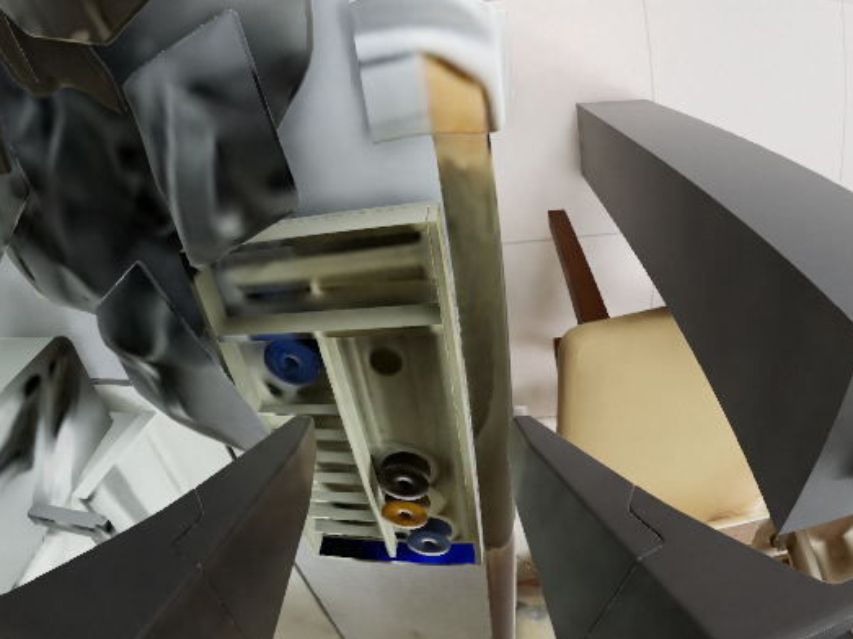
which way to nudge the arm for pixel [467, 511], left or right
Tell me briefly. Pixel [467, 511]? right.
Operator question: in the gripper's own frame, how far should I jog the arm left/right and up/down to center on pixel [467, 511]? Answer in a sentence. The sideways and vertical offset from the gripper's axis to pixel [467, 511] is 2.8 cm to the right and 10.9 cm down.
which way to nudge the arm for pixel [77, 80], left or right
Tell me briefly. Pixel [77, 80]? left.
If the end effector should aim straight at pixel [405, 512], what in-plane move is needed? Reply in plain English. 0.1 cm to the left and 10.9 cm down to line up with pixel [405, 512].
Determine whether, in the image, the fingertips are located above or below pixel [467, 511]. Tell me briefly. The fingertips appear above pixel [467, 511] in the image.
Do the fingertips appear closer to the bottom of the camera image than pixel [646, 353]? Yes.
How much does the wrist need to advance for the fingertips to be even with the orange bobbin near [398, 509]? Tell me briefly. Estimated 5.6 cm.
